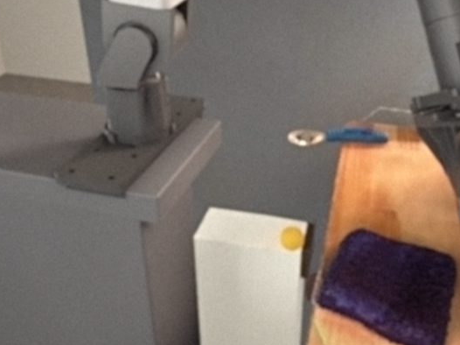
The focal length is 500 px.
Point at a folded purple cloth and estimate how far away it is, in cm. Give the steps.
Position in the image: (398, 274)
Edges: (326, 271), (451, 308)
Size in pixels = √((451 - 326)² + (308 - 271)²) = 130 px
Real size ≈ 10.3 cm
Distance from the camera = focal length · real size / size in pixels = 500 · 10.3 / 130 = 39.6 cm
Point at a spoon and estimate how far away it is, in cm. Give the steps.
Position in the image: (352, 132)
Edges: (287, 136), (388, 135)
Size in pixels = √((388 - 287)² + (136 - 135)²) = 101 px
Real size ≈ 13.4 cm
Distance from the camera = focal length · real size / size in pixels = 500 · 13.4 / 101 = 66.3 cm
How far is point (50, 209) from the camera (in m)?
0.504
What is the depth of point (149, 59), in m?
0.444
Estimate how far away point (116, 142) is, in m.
0.497
